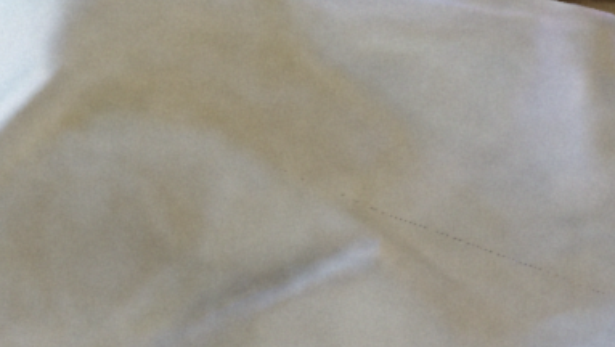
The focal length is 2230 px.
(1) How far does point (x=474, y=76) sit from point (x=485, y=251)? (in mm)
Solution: 32 mm
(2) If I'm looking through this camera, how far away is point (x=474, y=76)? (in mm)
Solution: Close to 292 mm.
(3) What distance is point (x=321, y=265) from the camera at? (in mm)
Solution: Depth: 260 mm.
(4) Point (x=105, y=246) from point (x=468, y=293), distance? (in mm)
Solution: Close to 43 mm.
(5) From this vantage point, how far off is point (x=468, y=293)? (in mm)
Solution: Its depth is about 262 mm.
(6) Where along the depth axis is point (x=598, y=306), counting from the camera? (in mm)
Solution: About 267 mm.
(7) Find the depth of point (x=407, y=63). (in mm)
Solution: I'd say 292 mm.
